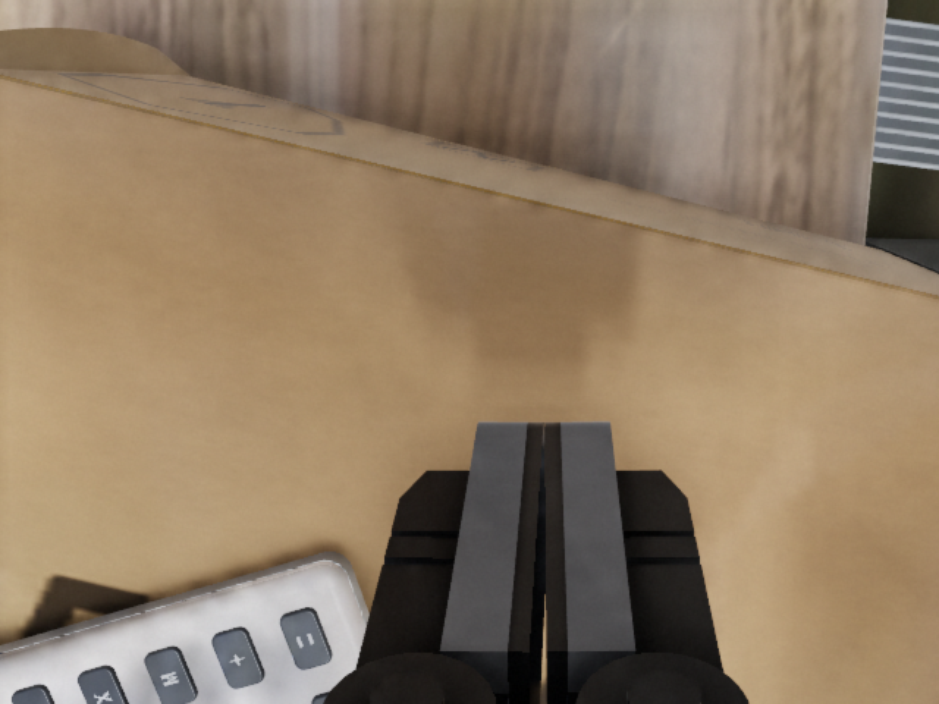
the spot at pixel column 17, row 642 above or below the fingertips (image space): below
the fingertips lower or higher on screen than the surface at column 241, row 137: lower
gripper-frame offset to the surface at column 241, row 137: left: 3.8 cm, then up: 2.9 cm, then forward: 4.4 cm
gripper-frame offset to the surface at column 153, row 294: left: 5.0 cm, then up: 1.0 cm, then forward: 3.8 cm
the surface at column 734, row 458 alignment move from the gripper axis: right: 2.4 cm, then down: 1.1 cm
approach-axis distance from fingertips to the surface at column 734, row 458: 3.2 cm
